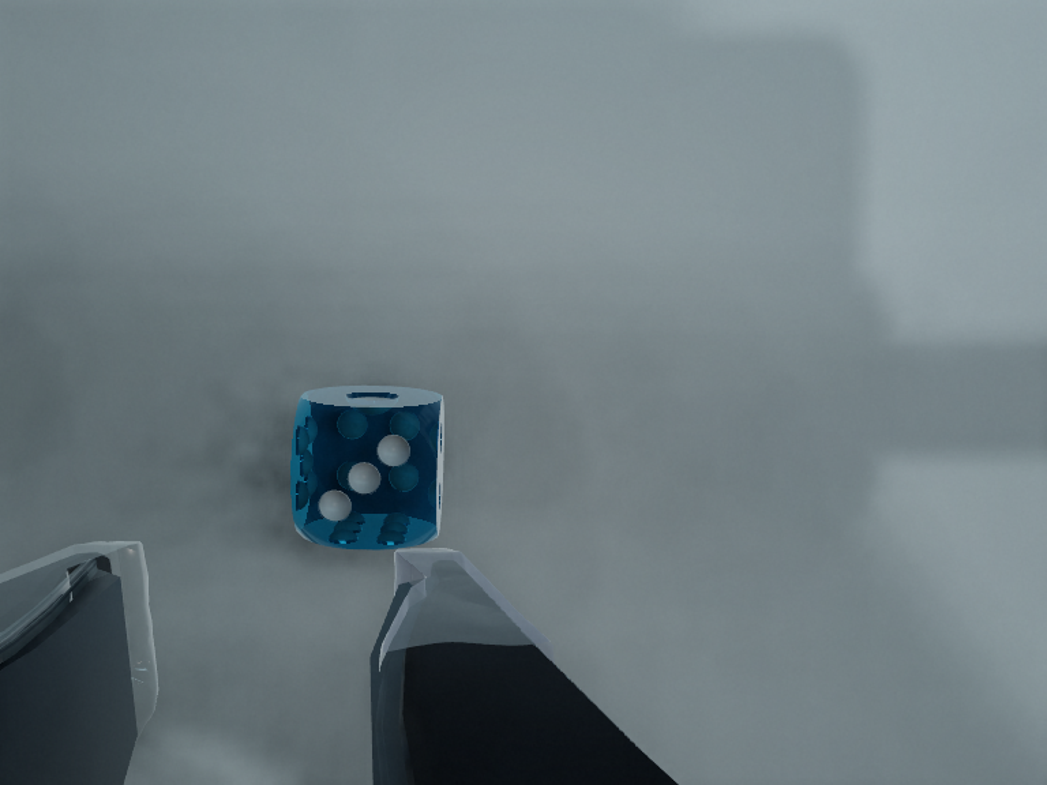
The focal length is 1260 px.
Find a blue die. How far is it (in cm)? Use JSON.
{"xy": [338, 483], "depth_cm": 10.2}
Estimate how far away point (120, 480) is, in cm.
11.5
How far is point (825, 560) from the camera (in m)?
0.117
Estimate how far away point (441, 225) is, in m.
0.111
